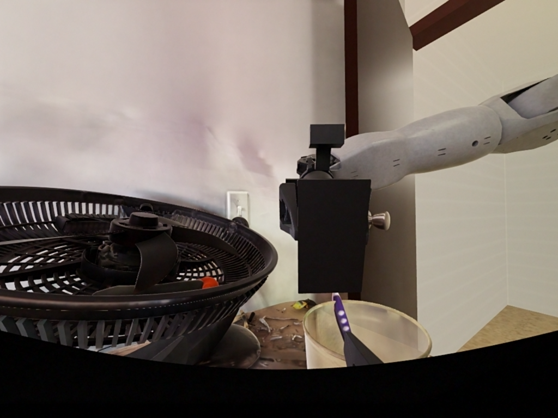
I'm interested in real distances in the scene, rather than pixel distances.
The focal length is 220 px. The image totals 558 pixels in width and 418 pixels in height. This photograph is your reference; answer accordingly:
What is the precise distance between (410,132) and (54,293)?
56.8cm

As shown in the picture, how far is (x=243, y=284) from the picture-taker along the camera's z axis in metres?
0.240

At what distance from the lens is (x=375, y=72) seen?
2.509 ft

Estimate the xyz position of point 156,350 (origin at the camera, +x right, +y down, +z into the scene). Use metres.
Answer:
(-0.215, 0.249, 0.386)

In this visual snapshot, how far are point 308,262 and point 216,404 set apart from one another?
220 millimetres

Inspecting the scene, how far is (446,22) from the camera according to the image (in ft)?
3.823

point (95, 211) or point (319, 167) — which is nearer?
point (319, 167)

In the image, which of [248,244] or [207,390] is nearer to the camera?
[207,390]

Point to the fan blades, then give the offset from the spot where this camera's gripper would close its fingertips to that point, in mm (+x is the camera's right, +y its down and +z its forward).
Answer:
(150, 258), offset (-160, -12, 160)

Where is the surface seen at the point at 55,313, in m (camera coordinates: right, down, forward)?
(-0.161, 0.076, 0.159)

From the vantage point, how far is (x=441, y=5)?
1145mm

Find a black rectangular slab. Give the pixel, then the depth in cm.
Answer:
[338, 253], 23.1 cm

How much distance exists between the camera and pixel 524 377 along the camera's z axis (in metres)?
0.013

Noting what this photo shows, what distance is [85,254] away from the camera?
0.334 metres

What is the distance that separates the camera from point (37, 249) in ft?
1.158

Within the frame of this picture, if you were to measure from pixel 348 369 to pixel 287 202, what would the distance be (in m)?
0.244

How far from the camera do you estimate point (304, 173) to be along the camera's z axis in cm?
36.5

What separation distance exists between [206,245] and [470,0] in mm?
1623

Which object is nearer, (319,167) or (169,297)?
(169,297)
